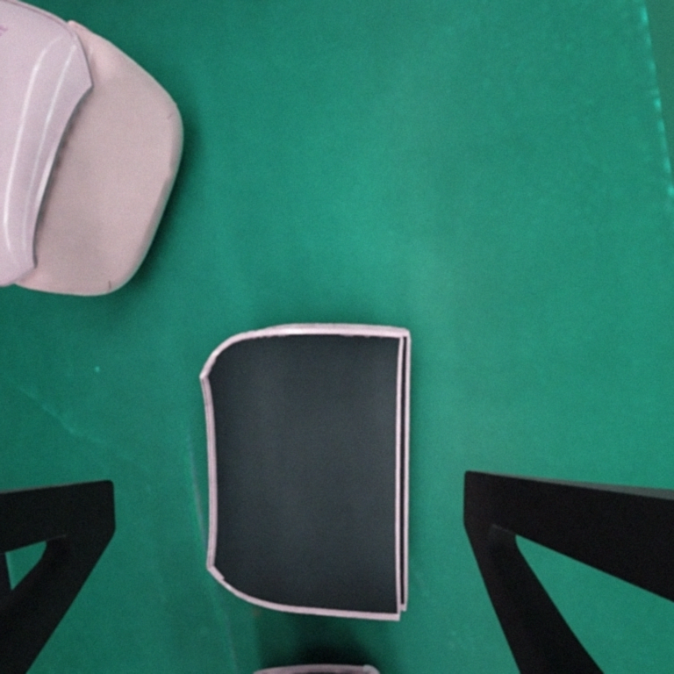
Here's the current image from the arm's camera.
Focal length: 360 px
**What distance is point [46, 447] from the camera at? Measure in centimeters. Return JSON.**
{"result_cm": 23.0}

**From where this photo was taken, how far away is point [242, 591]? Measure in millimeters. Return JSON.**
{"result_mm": 131}

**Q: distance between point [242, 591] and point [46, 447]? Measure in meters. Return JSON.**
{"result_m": 0.183}

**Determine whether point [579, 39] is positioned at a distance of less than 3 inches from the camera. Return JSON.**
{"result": false}

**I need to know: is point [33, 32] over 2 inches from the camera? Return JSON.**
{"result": true}

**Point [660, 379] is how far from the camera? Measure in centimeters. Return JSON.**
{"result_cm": 11.9}

